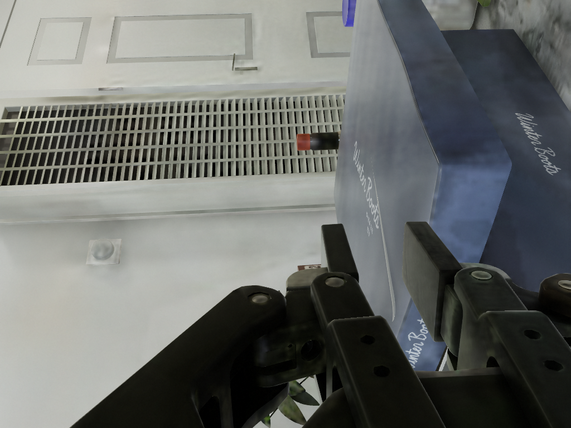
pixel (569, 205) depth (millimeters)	315
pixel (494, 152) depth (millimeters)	227
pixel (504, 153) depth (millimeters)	226
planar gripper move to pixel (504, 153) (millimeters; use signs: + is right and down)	69, -16
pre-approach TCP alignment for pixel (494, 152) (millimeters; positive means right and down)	65, -16
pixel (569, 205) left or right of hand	right
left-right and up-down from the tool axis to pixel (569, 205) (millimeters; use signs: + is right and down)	149, 36
